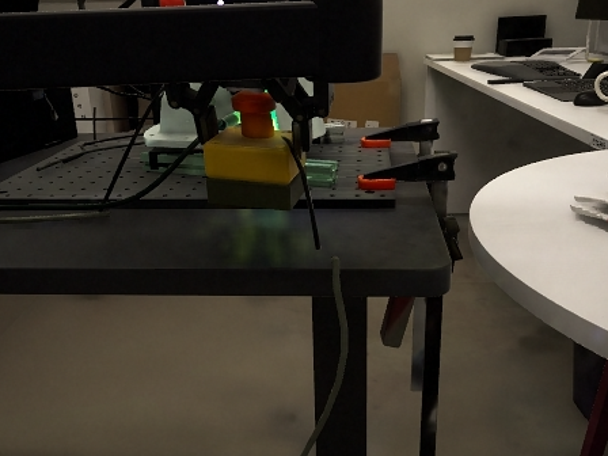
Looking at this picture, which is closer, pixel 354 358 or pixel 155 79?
pixel 155 79

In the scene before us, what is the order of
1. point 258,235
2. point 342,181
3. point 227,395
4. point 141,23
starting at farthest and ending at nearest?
1. point 227,395
2. point 342,181
3. point 258,235
4. point 141,23

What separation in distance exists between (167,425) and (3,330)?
85.4 centimetres

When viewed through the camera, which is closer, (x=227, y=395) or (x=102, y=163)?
(x=102, y=163)

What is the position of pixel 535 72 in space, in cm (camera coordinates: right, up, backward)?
(75.1, 50.5, -216.2)

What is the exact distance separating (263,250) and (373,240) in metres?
0.10

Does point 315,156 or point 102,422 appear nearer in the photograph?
point 315,156

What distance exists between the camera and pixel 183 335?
2099mm

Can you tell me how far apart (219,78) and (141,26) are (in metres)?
0.03

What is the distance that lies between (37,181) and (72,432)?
3.509ft

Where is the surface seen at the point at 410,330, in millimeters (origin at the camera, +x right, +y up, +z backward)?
(339, -327, -2098)

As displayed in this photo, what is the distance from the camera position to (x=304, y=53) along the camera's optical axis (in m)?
0.21

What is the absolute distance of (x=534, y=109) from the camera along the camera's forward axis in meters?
1.61

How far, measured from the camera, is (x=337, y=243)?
1.889 feet

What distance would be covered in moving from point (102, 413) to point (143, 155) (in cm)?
112.7

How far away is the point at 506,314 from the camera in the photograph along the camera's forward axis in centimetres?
219.0

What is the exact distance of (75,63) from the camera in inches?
8.23

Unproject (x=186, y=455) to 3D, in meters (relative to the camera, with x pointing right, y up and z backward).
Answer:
(-0.278, -0.538, -1.537)

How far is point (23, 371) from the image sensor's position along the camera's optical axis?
1.92m

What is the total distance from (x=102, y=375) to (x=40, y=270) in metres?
1.45

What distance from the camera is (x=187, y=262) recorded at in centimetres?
54.2

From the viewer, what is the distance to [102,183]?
0.75 m

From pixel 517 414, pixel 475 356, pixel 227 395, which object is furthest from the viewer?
pixel 475 356
